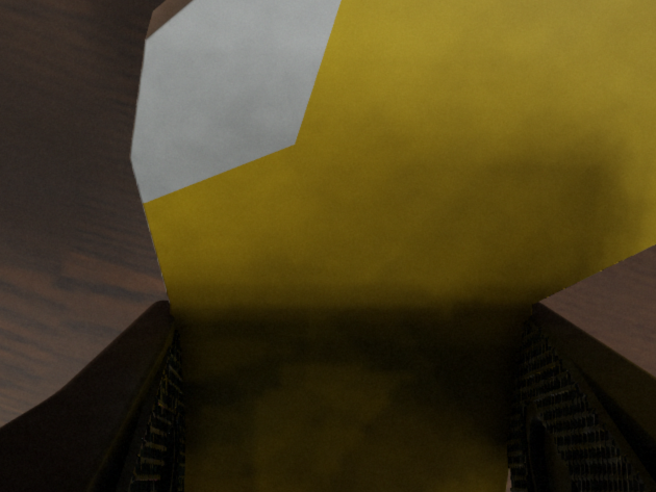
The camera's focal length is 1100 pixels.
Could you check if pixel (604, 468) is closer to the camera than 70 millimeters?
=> no
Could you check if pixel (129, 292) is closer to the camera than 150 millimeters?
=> no
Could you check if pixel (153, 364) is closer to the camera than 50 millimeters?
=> no
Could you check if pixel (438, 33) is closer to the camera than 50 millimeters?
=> no
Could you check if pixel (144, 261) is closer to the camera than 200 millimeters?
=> no
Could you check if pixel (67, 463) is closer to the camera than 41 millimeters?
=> no
